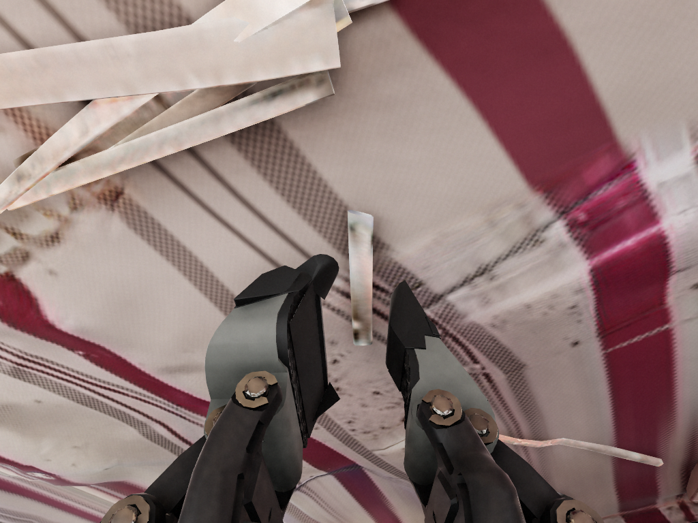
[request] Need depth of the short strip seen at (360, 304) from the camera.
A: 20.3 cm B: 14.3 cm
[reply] B: 14.3 cm
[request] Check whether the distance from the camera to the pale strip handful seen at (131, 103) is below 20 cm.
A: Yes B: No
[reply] A: Yes
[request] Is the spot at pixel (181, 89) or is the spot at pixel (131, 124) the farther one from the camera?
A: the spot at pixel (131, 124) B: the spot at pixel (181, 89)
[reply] A: the spot at pixel (131, 124)
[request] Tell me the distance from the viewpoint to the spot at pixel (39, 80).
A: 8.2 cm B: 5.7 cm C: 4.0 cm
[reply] A: 8.2 cm
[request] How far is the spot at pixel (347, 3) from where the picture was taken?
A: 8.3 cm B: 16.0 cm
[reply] A: 8.3 cm
